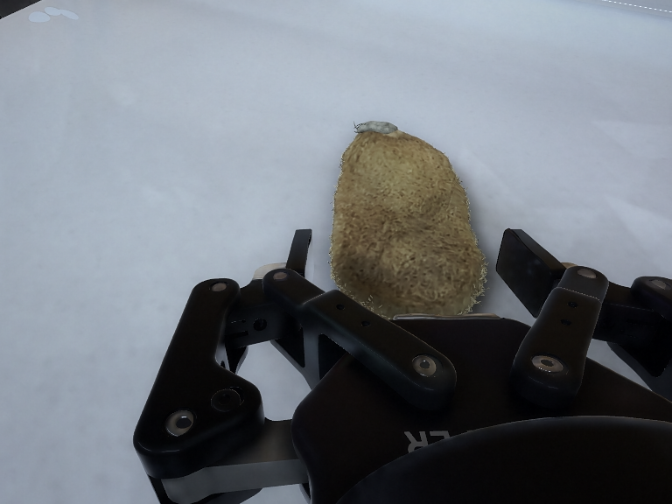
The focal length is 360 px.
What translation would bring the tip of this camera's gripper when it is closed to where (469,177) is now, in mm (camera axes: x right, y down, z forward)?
(55, -40, 59)

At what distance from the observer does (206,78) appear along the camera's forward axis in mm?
295

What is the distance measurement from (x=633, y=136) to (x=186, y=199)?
310mm

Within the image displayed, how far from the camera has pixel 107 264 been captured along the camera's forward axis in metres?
0.193

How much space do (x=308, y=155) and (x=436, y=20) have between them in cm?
23.0

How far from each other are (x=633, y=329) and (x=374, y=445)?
0.100 m

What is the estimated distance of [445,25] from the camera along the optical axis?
348 mm

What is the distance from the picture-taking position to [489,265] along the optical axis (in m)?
0.194

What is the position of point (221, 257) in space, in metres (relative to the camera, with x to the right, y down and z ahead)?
(-0.062, 0.003, 0.196)

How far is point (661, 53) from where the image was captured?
0.320 m

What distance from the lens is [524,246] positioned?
0.141 m

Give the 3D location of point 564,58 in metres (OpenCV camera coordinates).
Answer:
(0.201, -0.171, 0.315)

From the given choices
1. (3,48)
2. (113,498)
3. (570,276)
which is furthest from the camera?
(3,48)

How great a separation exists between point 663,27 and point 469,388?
1.532ft

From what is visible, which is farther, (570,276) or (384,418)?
(570,276)

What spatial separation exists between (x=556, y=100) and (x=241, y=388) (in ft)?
1.039

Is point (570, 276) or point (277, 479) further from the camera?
point (570, 276)

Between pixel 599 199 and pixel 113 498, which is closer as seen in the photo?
pixel 113 498

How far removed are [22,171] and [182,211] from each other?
0.117m

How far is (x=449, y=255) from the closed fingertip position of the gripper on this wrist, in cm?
2.6

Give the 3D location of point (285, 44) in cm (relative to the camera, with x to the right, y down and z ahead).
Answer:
(-4.6, -19.0, 32.7)

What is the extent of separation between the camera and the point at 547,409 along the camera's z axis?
0.073m

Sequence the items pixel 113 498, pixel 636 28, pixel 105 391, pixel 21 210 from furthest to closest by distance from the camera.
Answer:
pixel 636 28 > pixel 21 210 > pixel 105 391 > pixel 113 498

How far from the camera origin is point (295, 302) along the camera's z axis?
0.336 feet

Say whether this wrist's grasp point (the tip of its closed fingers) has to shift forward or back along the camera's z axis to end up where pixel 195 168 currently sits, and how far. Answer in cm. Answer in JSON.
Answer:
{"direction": "forward", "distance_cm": 6.2}

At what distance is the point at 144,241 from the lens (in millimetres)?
202

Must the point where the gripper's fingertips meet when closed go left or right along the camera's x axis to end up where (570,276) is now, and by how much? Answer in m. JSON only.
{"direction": "right", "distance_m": 0.044}
